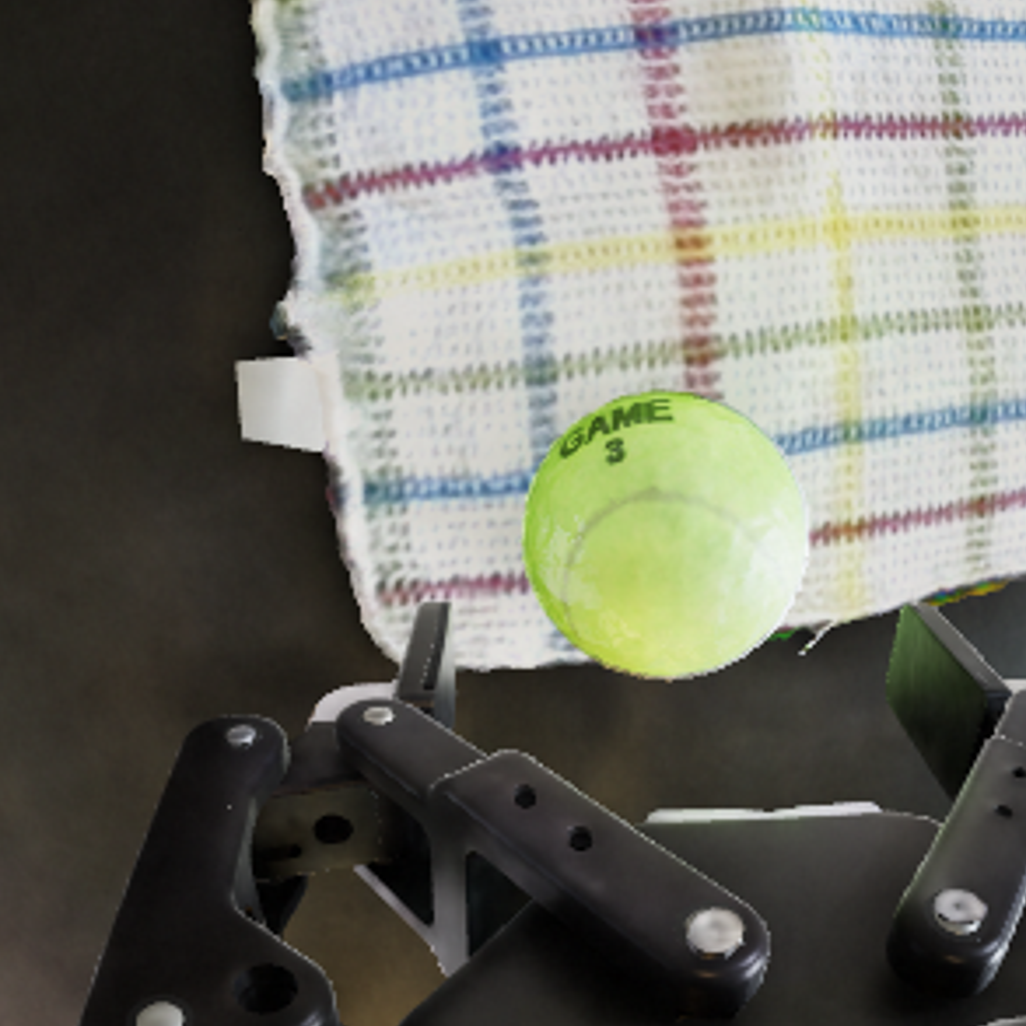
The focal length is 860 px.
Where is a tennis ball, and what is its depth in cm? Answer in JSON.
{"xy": [649, 562], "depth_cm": 17.2}
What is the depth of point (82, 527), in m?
0.243
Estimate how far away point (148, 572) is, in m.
0.249
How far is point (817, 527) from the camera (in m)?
0.241
